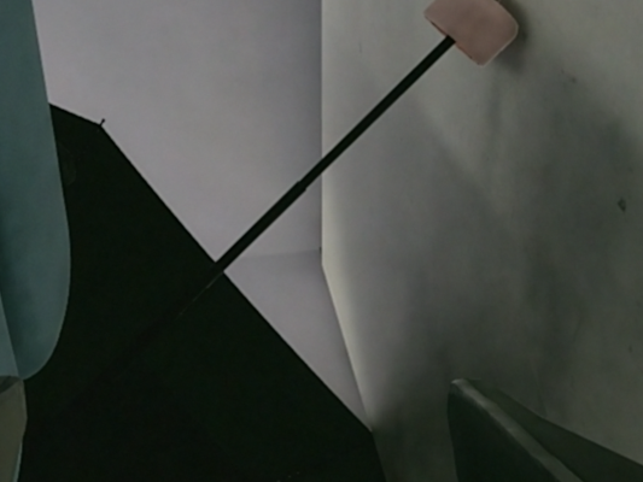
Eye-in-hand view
The sideways correction needed to align the end effector with point x=626, y=194 is fourteen centimetres right.
Point x=576, y=57 lies roughly twenty-one centimetres from the fingertips.
Depth-wise, along the approach, point x=626, y=194 lies in front of the fingers by eleven centimetres.
